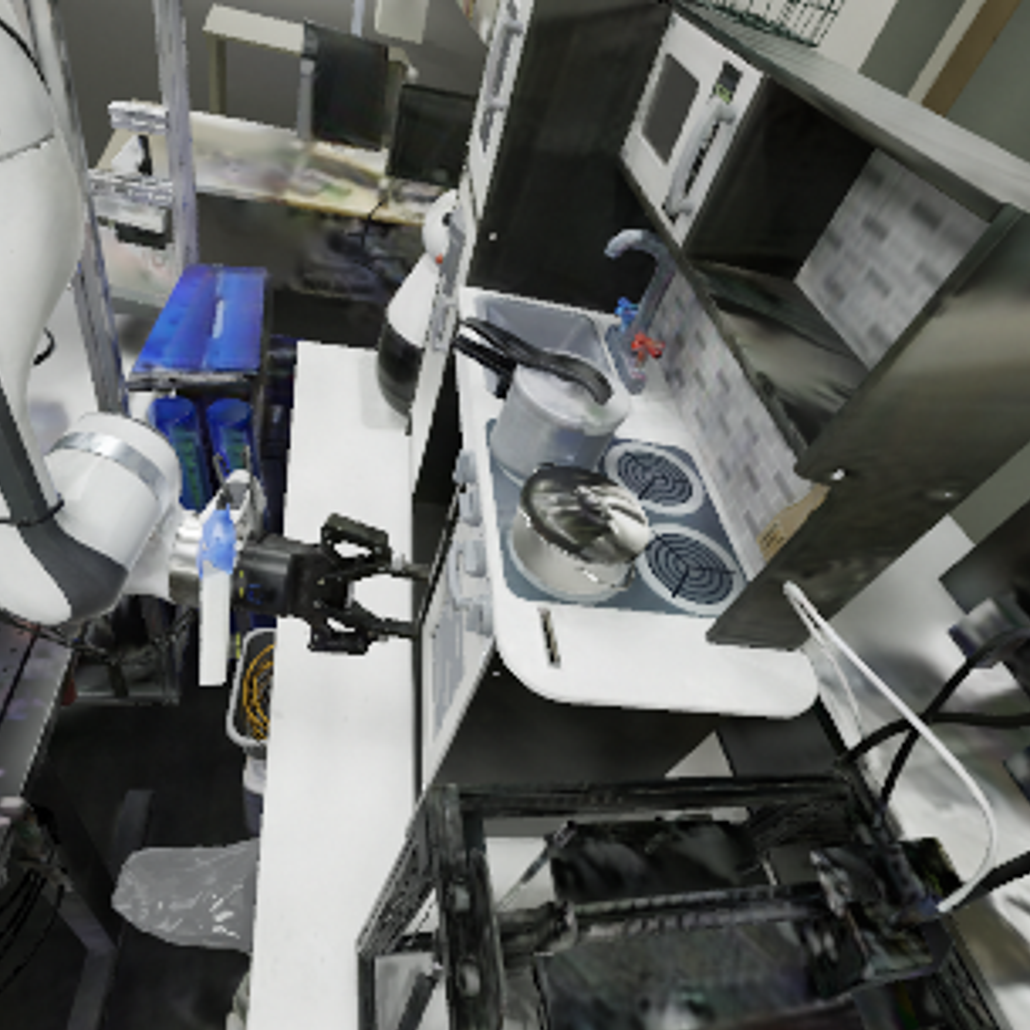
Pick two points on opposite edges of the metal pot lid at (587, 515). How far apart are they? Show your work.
True size ≈ 11.8 cm
Endpoints: (523, 483), (644, 544)
Size in pixels = √((644 − 523)² + (544 − 483)²) = 136 px
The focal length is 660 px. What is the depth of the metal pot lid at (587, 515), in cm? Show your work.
Depth = focal length × true size ÷ size in pixels = 660 × 11.8 ÷ 136 = 57.3 cm
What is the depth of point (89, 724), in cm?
174.2
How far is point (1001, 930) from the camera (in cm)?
51.1
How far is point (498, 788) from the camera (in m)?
0.493
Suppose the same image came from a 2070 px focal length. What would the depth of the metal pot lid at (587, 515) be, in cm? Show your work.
Depth = focal length × true size ÷ size in pixels = 2070 × 11.8 ÷ 136 = 179.6 cm
